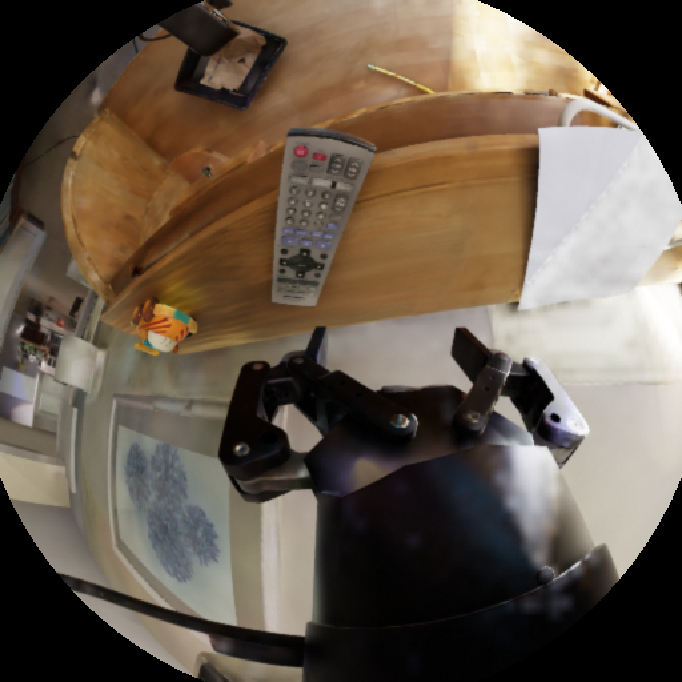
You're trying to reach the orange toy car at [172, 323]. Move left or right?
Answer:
Left, as far as I can tell.
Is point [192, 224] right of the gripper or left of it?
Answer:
It's left for point [192, 224].
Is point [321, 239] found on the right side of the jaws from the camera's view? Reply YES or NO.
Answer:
NO.
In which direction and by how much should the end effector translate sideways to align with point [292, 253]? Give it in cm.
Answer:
About 7.4cm to the left.
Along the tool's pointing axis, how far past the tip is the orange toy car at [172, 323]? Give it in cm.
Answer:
Something like 9.4cm.
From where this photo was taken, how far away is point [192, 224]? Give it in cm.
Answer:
Looks like 23.0cm.
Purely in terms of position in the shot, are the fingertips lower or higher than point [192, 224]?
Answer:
In the shot, the fingertips appear lower than point [192, 224].
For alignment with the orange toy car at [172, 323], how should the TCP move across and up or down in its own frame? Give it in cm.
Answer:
It's 25.3cm to the left and 3.6cm down.
